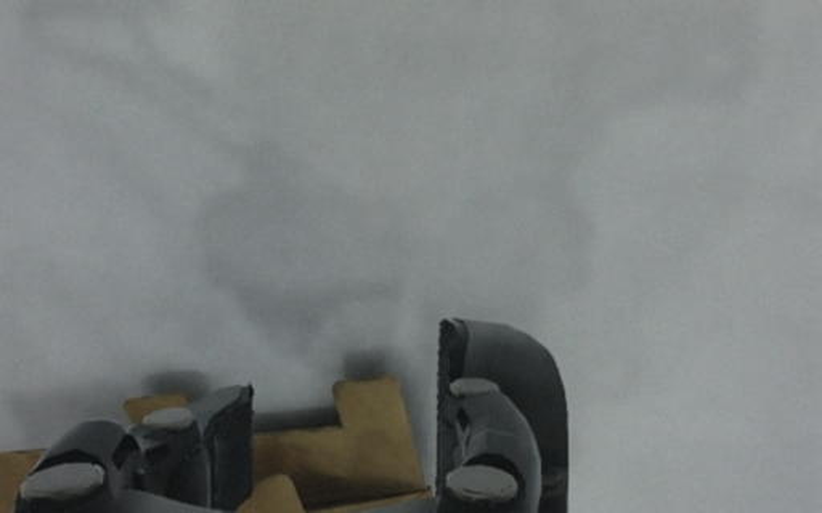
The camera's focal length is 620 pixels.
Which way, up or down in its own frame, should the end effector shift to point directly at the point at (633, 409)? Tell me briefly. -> Move the gripper down.
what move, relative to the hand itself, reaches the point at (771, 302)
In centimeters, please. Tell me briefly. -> Looks like 11.3 cm right, 2.5 cm up and 2.1 cm forward.
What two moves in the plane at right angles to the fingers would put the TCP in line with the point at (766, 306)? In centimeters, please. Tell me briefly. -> About 11.2 cm right and 2.3 cm up.
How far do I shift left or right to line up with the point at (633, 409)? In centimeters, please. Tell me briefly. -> About 8.2 cm right, I think.
